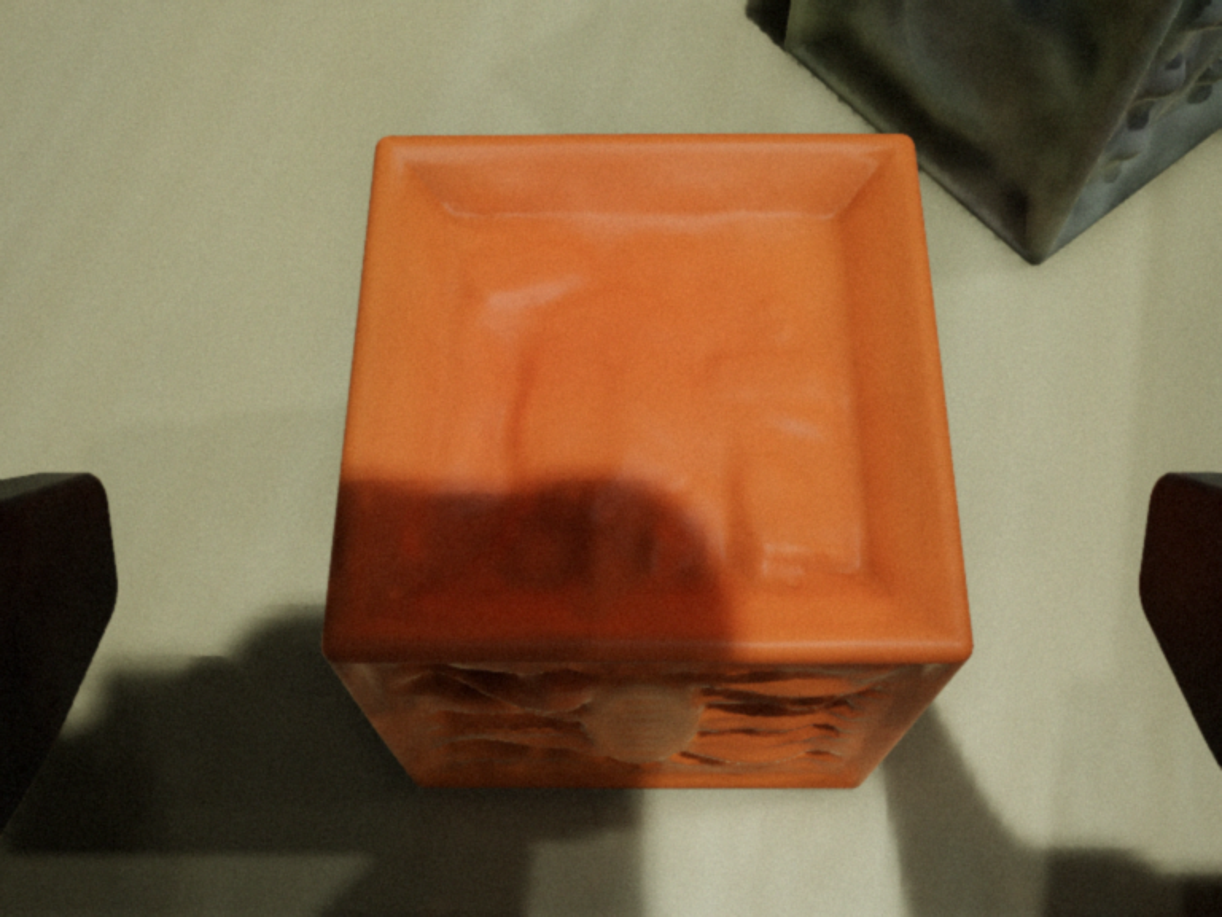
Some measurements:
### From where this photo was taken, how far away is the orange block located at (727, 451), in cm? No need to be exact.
11 centimetres

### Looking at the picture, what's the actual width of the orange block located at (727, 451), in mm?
53 millimetres

